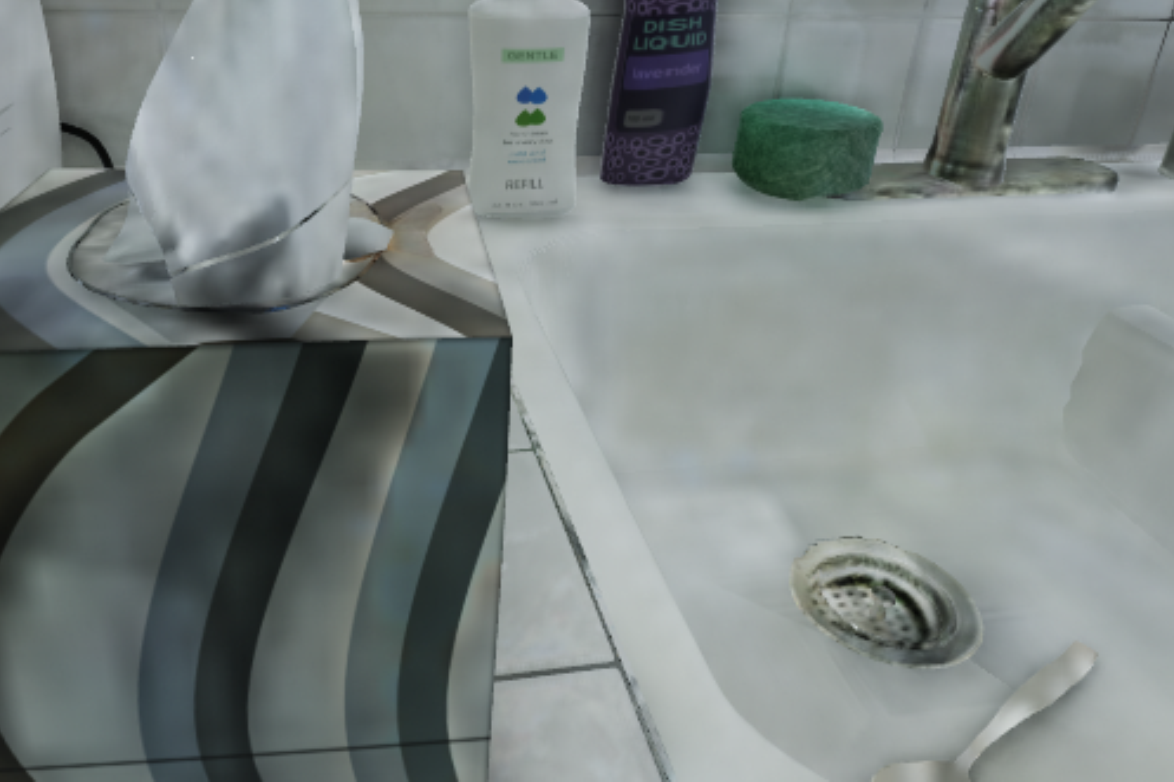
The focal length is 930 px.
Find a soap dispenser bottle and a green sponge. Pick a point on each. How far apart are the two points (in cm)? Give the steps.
Soap dispenser bottle: at (539, 173), depth ≈ 59.9 cm
Green sponge: at (811, 145), depth ≈ 63.5 cm
Gap in the image plane ≈ 18.8 cm
Depth gap = 63.5 - 59.9 = 3.6 cm
Distance = √(gap in the image plane² + depth gap²) = √(18.8² + 3.6²) = 19.1 cm
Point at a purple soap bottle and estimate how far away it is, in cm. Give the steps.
Position in the image: (667, 29)
Edges: (623, 8), (715, 17)
Apparent size = √((715 - 623)² + (17 - 8)²) = 92 px
Real size ≈ 6.4 cm
Distance from the camera = focal length × real size / apparent size = 930 × 6.4 / 92 = 64.7 cm
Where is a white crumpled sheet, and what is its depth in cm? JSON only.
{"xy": [209, 142], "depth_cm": 15.4}
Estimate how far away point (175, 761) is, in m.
0.197
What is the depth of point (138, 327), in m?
0.163
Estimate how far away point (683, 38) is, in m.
0.640
